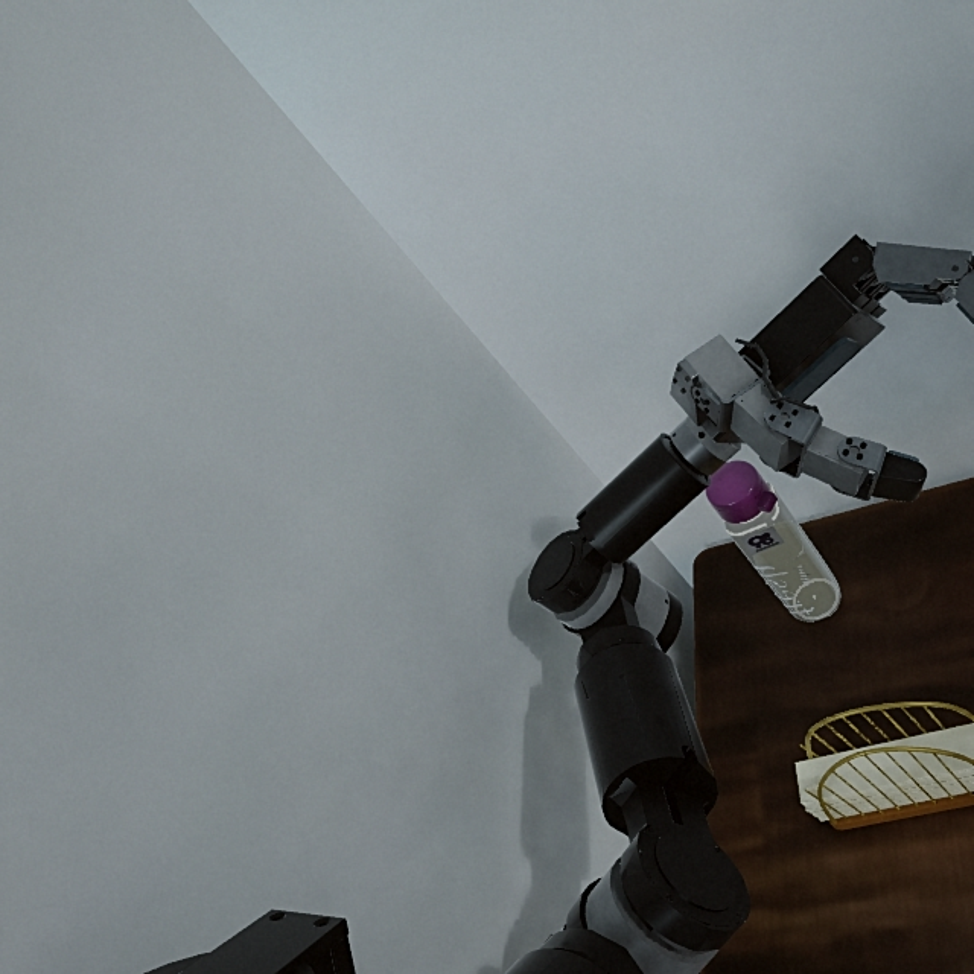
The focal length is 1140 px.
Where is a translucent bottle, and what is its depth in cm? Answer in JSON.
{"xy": [779, 565], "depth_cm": 100.2}
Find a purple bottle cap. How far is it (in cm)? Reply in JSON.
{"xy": [743, 486], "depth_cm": 94.3}
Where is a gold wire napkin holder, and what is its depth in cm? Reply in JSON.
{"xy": [886, 813], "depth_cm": 91.8}
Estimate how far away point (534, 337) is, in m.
0.994
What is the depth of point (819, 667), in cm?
104.0
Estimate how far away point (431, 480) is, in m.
0.867
